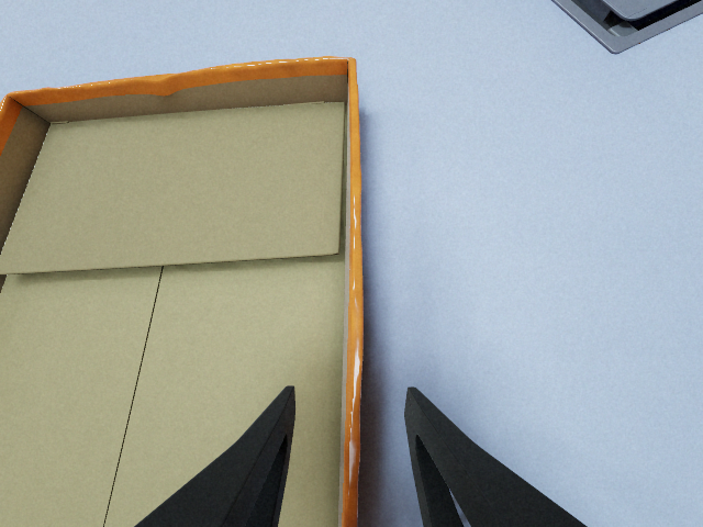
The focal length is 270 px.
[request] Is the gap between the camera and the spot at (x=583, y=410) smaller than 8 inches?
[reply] yes
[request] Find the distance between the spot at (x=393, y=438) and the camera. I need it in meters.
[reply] About 0.133 meters from the camera.
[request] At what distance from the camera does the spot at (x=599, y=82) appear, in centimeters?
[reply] About 17.2 centimeters from the camera.
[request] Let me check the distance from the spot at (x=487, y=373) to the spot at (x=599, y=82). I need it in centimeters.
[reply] Around 19.9 centimeters, point to point.
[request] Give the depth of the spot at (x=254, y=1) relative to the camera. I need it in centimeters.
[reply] Around 24.0 centimeters.
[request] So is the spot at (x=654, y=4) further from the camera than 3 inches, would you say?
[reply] yes
